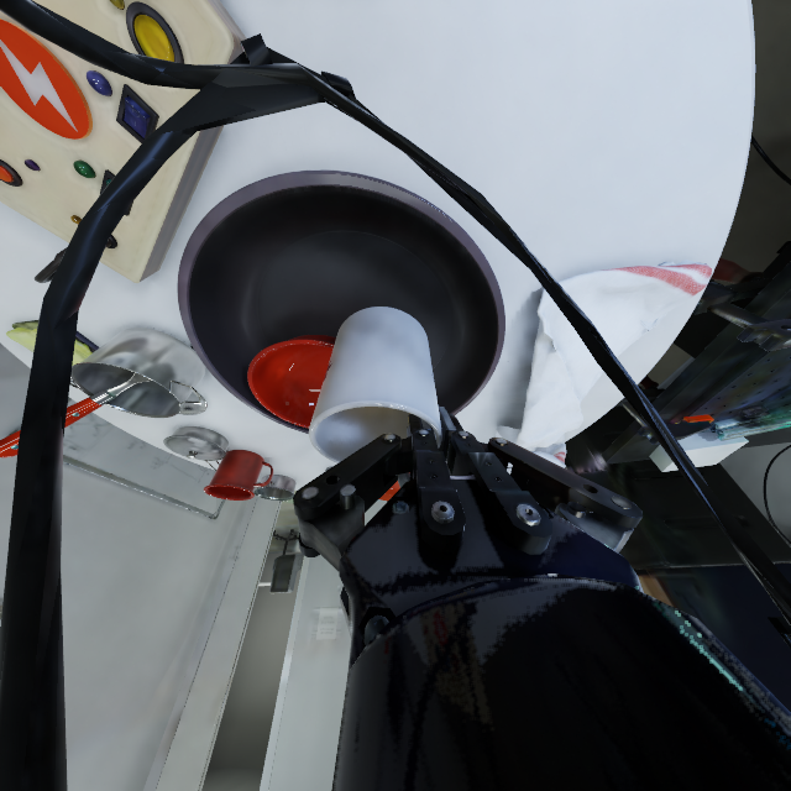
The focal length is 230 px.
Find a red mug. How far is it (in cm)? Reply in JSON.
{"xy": [245, 475], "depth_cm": 47.4}
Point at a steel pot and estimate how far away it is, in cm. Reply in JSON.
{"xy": [101, 373], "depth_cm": 27.2}
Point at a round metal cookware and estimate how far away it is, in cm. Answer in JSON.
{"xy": [189, 450], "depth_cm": 42.9}
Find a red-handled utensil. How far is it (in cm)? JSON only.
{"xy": [97, 401], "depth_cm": 26.1}
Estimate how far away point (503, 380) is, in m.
0.359
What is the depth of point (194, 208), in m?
0.193
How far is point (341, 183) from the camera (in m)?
0.139
